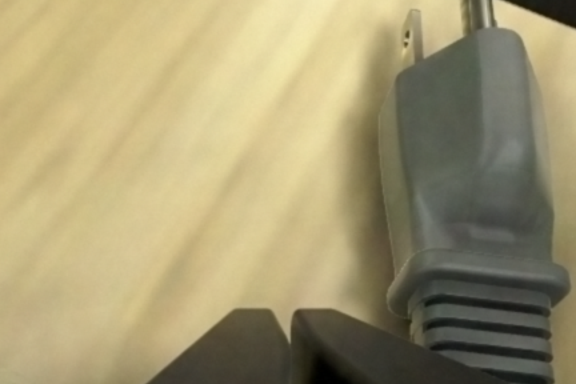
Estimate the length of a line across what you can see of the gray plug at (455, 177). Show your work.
Physical size ~ 2.3 cm
Edges: (382, 181), (551, 172)
Size in the image = sqrt((551 - 382)**2 + (181 - 172)**2) = 169 px
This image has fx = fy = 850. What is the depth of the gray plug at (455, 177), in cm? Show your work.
Distance = focal length * physical size / size in the image = 850 * 2.3 / 169 = 11.6 cm
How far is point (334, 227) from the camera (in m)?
0.13
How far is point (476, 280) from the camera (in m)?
0.11
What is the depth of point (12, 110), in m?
0.14
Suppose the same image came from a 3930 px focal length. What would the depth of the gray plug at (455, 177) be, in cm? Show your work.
Distance = focal length * physical size / size in the image = 3930 * 2.3 / 169 = 53.5 cm
